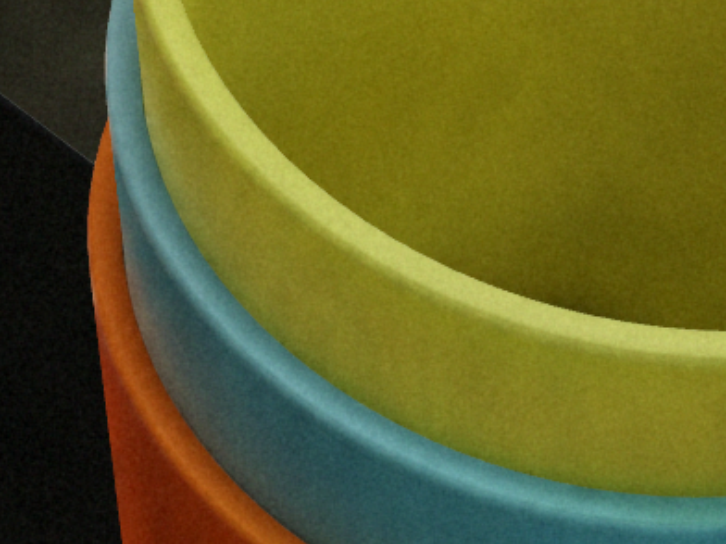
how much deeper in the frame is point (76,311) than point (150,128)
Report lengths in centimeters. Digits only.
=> 12.2
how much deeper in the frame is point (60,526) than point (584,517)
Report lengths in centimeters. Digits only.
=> 12.2
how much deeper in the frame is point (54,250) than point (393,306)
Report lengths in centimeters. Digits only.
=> 15.0
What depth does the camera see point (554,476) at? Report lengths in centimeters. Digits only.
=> 49.6
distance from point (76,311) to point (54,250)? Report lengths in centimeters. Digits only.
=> 0.7
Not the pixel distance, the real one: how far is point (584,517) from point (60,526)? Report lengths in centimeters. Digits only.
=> 12.9
